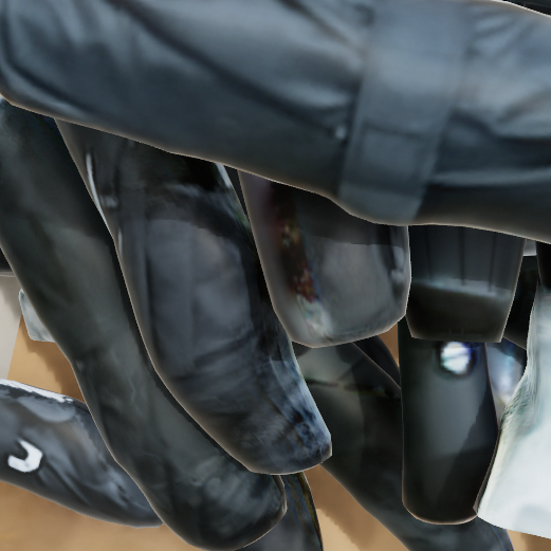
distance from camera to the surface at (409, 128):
6.1 in.
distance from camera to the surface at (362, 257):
7.7 in.
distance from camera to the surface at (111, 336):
10.4 in.
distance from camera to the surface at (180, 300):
9.0 in.
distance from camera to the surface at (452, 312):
8.8 in.
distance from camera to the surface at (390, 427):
11.5 in.
